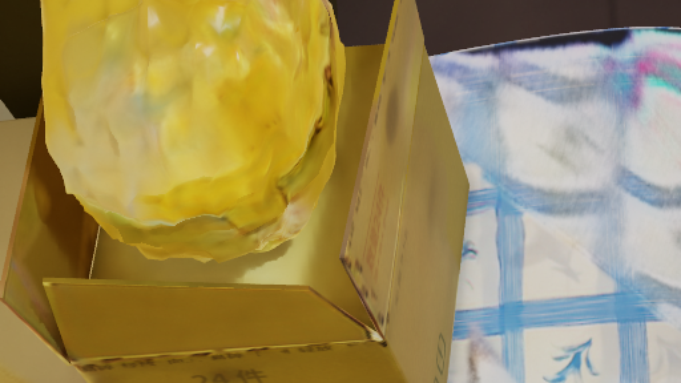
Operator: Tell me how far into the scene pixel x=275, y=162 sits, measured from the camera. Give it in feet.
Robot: Somewhere near 5.2 feet.
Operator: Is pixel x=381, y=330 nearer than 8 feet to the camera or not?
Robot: Yes
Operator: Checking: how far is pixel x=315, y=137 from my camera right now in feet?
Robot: Approximately 5.3 feet.
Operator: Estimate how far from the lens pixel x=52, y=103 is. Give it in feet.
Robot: Depth: 5.2 feet.
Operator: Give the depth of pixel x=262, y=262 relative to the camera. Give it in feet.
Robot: 5.7 feet from the camera.
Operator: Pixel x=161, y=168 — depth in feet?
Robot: 5.1 feet from the camera.
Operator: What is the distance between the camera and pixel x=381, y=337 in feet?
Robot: About 5.5 feet.
